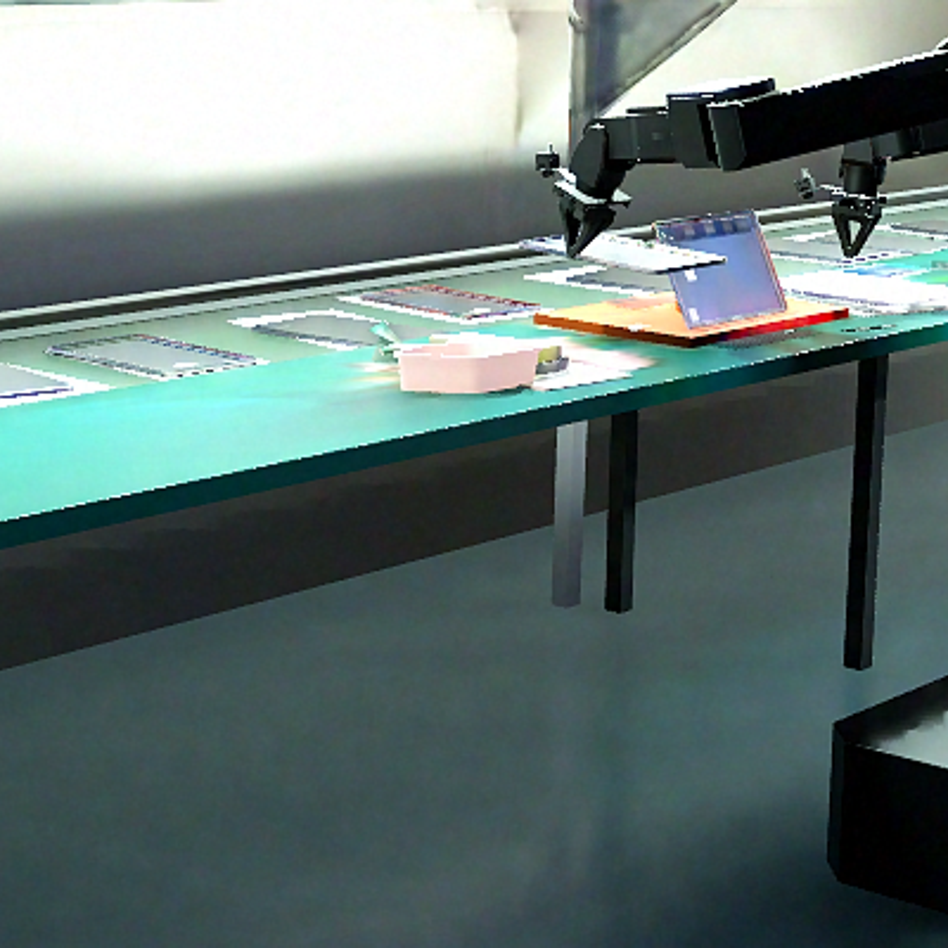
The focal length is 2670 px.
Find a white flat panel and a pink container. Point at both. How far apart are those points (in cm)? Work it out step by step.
White flat panel: pixel (633, 250), depth ≈ 383.0 cm
Pink container: pixel (496, 370), depth ≈ 348.5 cm
Difference in the image plane ≈ 25.3 cm
Depth difference = 383.0 - 348.5 = 34.5 cm
Distance = sqrt(difference in the image plane^2 + depth difference^2) = sqrt(25.3^2 + 34.5^2) = 42.8 cm
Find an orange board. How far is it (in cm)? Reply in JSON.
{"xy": [591, 321], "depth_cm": 397.3}
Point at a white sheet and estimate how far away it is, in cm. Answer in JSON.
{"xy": [878, 285], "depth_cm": 440.6}
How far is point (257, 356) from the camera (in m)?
3.784
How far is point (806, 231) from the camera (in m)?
5.391
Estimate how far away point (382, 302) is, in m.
4.257
